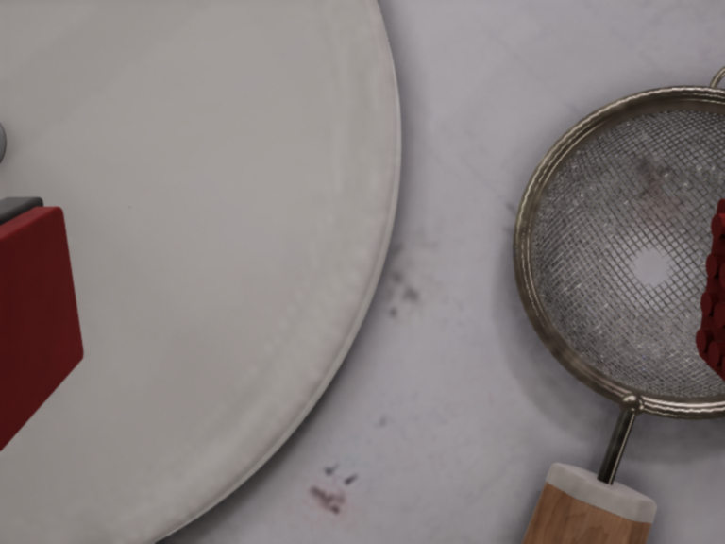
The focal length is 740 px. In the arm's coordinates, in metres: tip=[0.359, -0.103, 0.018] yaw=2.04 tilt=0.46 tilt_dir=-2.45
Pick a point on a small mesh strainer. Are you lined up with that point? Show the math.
Small mesh strainer: pixel (591, 515)
Spot straight below the gripper: (410, 296)
Offset right in the image ≈ 0.035 m
Offset up in the image ≈ -0.044 m
Image right, in the arm's axes = (cos(yaw), sin(yaw)) = (cos(2.04), sin(2.04)) = (-0.452, 0.892)
Image up, in the arm's axes = (-sin(yaw), cos(yaw)) = (-0.892, -0.452)
Move = offset right × image right + offset up × image up = 0.035 × (-0.452, 0.892) + (-0.044) × (-0.892, -0.452) = (0.023, 0.051) m
Goal = tip + move = (0.359, -0.103) + (0.023, 0.051) = (0.382, -0.052) m
Length of the move = √(0.023² + 0.051²) = 0.056 m
Lined up (within 0.02 m)? 0.056 ≥ 0.02, so no
